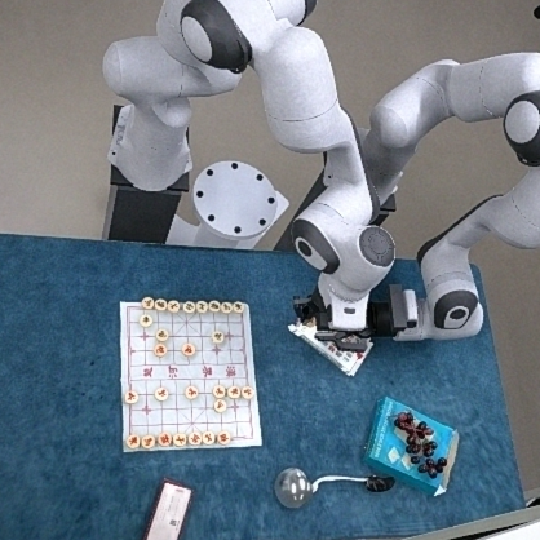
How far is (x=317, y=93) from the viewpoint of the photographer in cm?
108.9

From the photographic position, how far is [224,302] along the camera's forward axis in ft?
5.25

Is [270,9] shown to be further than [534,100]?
No

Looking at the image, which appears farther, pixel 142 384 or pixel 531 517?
pixel 142 384

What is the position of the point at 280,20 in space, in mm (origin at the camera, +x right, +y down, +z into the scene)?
(16, -356, 1084)

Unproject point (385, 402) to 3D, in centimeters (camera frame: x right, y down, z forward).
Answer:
(24.0, 27.4, 157.9)

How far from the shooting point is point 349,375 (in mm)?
1617

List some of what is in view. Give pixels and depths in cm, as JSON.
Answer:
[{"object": "silver ladle", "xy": [300, 491], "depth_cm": 144.5}, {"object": "white paper chess board", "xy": [136, 373], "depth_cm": 149.6}, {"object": "red box", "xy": [169, 509], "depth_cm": 139.0}]

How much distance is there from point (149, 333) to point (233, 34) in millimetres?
692

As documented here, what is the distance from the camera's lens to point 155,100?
1.40m

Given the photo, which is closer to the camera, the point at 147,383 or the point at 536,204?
the point at 536,204

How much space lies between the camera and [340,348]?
1528 millimetres

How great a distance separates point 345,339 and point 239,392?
0.864 feet

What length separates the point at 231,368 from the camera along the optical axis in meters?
1.55

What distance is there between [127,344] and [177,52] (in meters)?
0.58

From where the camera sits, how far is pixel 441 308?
1.47m

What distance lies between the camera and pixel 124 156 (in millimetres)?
1623

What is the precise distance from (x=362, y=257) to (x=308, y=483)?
1.591ft
